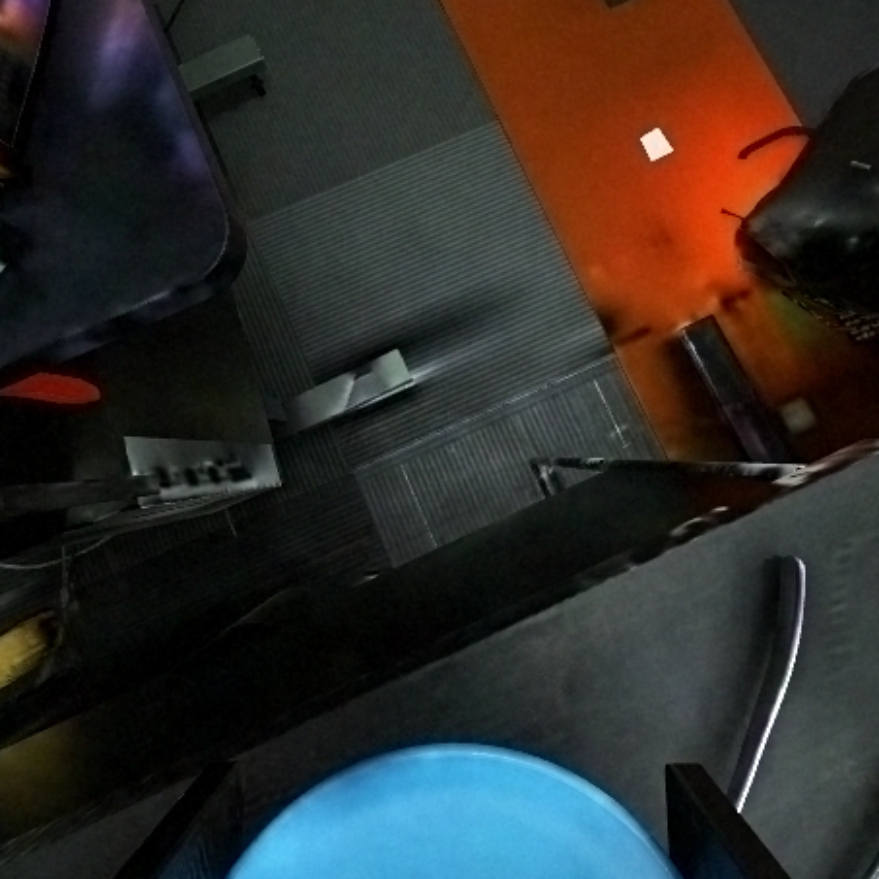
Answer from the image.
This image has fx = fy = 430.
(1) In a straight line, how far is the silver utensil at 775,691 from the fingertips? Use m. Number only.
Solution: 0.102
